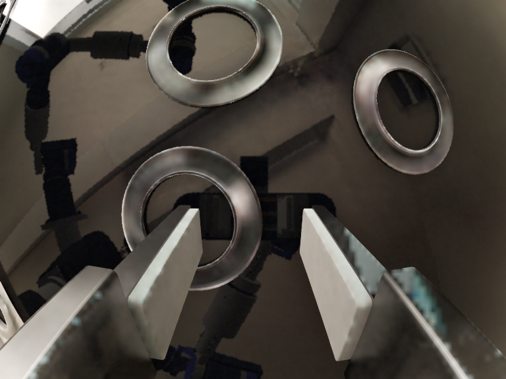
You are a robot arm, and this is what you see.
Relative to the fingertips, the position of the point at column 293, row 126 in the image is higher.
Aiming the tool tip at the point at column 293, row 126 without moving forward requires 0.018 m to the right and 0.036 m up.
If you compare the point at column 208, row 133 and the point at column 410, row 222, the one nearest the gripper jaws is the point at column 208, row 133.
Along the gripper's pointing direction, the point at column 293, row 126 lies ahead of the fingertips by 0.028 m.
